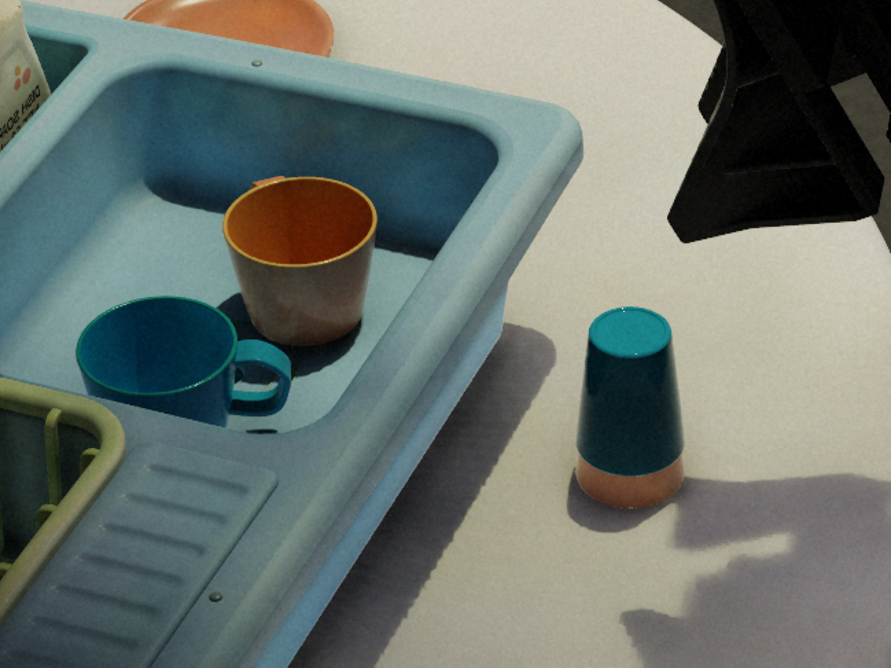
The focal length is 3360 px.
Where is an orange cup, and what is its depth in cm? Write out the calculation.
Position in the image: (321, 242)
Edges: (295, 344), (301, 177)
Span in the image = sqrt((301 - 295)^2 + (344 - 177)^2) = 167 px
Real span: about 6.6 cm
Distance from the camera = focal length * real span / span in the image = 3360 * 6.6 / 167 = 132.8 cm
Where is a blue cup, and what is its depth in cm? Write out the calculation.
Position in the image: (203, 358)
Edges: (81, 333), (290, 383)
Span in the image = sqrt((290 - 81)^2 + (383 - 333)^2) = 215 px
Real span: about 7.8 cm
Distance from the camera = focal length * real span / span in the image = 3360 * 7.8 / 215 = 121.9 cm
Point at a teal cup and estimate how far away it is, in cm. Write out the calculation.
Position in the image: (636, 392)
Edges: (630, 306), (630, 476)
Span in the image = 476 - 306 = 170 px
Real span: about 6.3 cm
Distance from the camera = focal length * real span / span in the image = 3360 * 6.3 / 170 = 124.5 cm
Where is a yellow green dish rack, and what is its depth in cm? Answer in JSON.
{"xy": [96, 477], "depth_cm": 111.4}
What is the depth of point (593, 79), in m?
1.485
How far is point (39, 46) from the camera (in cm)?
135.4
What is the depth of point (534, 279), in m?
1.368
